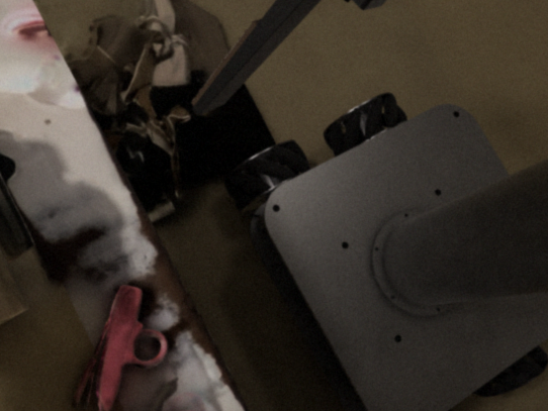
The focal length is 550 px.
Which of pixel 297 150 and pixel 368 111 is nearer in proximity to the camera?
pixel 297 150

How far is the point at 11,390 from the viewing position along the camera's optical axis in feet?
1.35

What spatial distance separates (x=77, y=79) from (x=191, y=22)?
306mm

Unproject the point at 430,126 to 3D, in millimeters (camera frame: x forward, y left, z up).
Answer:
(1075, -304, 154)

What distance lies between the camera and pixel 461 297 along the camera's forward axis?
822mm

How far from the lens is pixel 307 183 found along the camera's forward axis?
3.245ft

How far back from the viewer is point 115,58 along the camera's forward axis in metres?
1.20

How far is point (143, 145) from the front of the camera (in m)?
1.17

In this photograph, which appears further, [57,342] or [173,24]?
[173,24]

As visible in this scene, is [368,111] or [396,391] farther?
[368,111]

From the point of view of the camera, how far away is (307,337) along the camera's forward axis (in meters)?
1.06

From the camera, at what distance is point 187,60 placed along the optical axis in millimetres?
1255

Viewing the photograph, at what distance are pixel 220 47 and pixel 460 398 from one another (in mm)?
912

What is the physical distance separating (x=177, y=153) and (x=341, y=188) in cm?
38.4

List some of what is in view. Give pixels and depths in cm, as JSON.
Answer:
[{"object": "pink thread snips", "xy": [125, 297], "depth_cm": 42.9}]

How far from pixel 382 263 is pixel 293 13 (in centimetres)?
80.5

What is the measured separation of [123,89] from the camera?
1.19 metres

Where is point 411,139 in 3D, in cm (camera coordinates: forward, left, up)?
(105.9, -26.3, 12.6)
